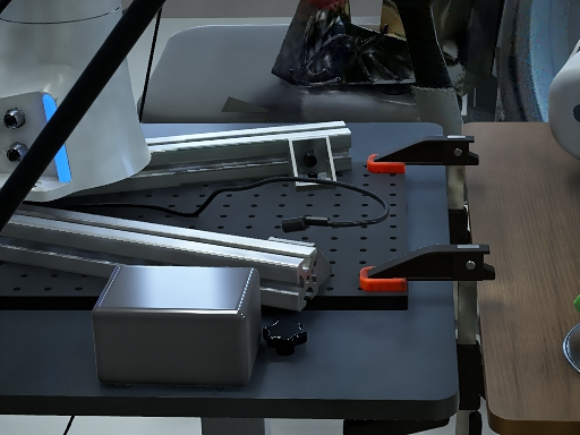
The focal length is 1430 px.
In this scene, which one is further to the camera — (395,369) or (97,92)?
(395,369)

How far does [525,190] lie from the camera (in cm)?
136.9

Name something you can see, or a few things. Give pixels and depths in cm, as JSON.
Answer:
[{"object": "grey box", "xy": [163, 331], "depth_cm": 100.8}, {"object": "dark shiny bag", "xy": [307, 52], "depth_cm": 219.2}, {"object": "black cable", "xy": [320, 220], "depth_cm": 103.0}]

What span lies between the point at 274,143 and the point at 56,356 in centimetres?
36.8

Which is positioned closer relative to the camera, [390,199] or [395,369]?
[395,369]

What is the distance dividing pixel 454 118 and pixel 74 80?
0.979 metres

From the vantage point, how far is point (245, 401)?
39.86 inches

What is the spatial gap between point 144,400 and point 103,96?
0.984 feet

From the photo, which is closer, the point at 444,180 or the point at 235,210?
the point at 235,210

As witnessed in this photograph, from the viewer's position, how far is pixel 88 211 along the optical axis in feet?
4.306

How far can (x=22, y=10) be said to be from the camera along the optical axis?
3.817ft

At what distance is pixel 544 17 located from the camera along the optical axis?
2067 millimetres

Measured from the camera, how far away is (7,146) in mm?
1201

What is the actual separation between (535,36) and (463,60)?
13.0 cm

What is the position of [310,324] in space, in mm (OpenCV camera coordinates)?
(16, 83, 1114)

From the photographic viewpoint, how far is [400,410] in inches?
39.59

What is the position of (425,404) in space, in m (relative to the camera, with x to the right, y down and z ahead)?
(0.095, 0.131, 1.002)

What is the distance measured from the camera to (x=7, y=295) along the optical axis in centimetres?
115.1
